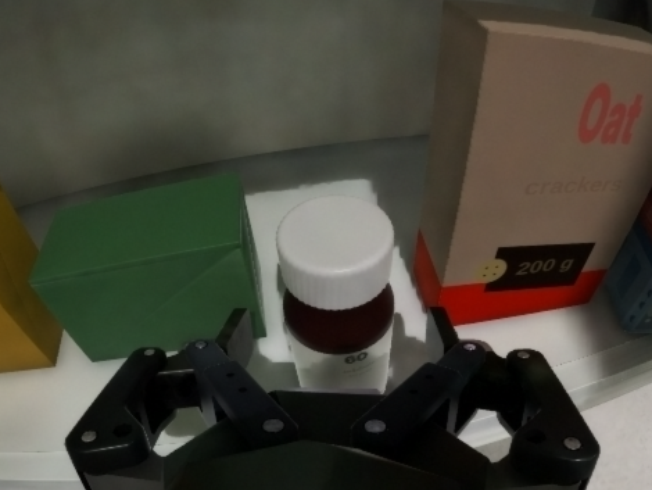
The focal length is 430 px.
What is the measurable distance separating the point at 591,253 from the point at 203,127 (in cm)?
32.8

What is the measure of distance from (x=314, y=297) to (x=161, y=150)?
0.30 metres

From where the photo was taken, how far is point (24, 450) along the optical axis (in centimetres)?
19.8

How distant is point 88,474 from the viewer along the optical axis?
9.2 centimetres

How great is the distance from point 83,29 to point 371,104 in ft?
0.87

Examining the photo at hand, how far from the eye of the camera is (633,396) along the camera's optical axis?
0.71 meters

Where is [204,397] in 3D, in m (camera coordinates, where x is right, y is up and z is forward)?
(-0.041, -0.049, 0.131)

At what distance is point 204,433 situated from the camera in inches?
4.10

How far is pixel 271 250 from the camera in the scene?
0.31 m

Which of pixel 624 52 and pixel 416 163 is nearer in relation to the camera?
pixel 624 52

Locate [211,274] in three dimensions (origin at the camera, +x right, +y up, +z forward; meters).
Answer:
(-0.057, -0.014, 0.209)

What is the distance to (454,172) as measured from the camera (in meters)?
0.18

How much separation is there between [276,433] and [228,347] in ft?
0.21

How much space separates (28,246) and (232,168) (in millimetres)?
199

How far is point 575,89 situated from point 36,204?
0.47m

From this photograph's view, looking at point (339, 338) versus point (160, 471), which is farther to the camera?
point (339, 338)

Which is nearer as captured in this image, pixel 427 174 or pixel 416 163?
pixel 427 174

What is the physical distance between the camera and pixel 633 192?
185 mm

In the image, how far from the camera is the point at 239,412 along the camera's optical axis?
0.335ft

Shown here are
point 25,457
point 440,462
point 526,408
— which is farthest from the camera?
point 25,457

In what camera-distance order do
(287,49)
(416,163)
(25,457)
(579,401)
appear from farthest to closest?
1. (416,163)
2. (287,49)
3. (579,401)
4. (25,457)

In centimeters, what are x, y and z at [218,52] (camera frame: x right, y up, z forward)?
(-9.1, 16.1, 32.7)

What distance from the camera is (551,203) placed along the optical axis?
186 millimetres
